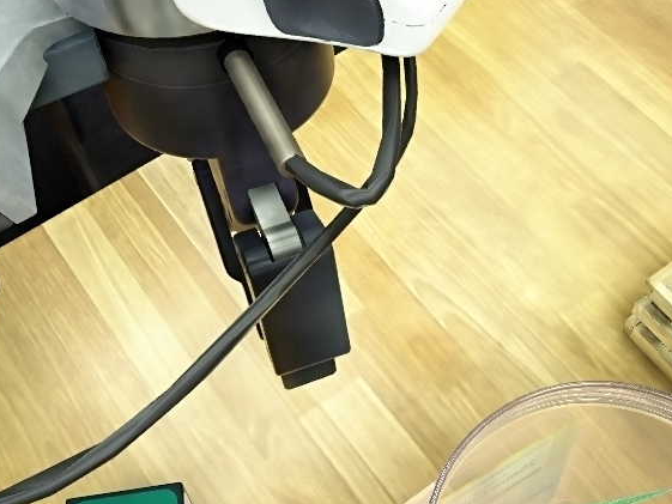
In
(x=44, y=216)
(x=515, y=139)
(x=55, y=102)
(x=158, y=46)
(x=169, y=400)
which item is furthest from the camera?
(x=44, y=216)

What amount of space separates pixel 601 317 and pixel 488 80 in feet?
0.59

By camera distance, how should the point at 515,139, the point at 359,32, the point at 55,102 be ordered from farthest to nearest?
the point at 55,102 > the point at 515,139 > the point at 359,32

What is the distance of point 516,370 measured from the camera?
0.55 metres

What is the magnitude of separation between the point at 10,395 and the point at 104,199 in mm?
133

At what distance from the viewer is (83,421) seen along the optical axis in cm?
55.2

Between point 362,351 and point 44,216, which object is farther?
point 44,216

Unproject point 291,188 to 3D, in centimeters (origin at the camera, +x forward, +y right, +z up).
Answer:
(33.1, -1.4, 2.0)

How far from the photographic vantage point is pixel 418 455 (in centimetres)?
53.0

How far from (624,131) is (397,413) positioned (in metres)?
0.23

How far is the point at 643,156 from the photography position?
0.62 metres

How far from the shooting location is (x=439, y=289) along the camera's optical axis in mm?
581

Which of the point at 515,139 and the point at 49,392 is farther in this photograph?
the point at 515,139

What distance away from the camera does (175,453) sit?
1.769 ft

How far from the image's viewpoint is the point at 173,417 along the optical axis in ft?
1.80

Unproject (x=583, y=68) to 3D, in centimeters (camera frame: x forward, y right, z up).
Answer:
(65.9, 15.7, 11.6)

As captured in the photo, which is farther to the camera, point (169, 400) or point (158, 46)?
point (158, 46)

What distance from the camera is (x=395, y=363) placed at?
559mm

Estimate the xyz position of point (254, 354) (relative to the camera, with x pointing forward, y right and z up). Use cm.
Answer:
(56.7, -4.4, -5.6)

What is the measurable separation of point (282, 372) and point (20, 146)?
0.12 meters

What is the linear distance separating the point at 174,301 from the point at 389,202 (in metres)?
0.14

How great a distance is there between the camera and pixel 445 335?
22.27 inches

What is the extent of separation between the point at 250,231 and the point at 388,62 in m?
0.08
